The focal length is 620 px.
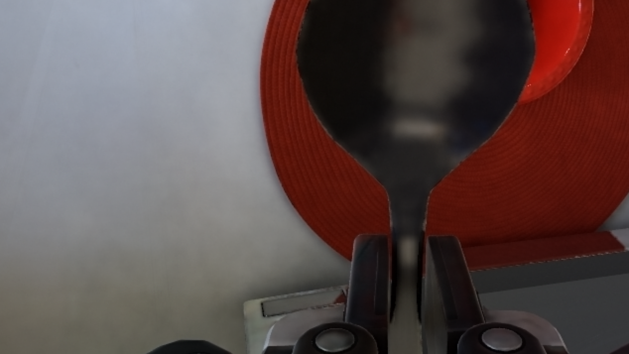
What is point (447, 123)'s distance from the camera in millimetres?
111

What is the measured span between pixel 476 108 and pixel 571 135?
47.7 cm

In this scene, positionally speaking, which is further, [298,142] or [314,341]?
[298,142]

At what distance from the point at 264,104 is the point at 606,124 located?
308 millimetres

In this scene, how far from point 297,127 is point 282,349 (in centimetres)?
41.0

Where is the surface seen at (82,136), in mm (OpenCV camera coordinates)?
(-171, -31, 484)

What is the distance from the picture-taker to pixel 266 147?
1.657ft

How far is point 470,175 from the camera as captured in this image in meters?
0.53

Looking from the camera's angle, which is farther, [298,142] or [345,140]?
[298,142]

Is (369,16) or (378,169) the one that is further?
(378,169)

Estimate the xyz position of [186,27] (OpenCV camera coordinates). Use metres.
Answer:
(-0.096, -0.113, 0.475)

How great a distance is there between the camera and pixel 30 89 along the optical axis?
0.47 meters

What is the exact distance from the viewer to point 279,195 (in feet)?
1.69

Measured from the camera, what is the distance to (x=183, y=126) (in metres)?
0.49

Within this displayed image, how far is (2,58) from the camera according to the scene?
464 mm

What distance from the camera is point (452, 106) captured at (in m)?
0.11

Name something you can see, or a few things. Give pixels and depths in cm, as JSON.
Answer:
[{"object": "silver spoon", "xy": [423, 38], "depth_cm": 9.7}]

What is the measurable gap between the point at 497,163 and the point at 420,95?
0.45 meters
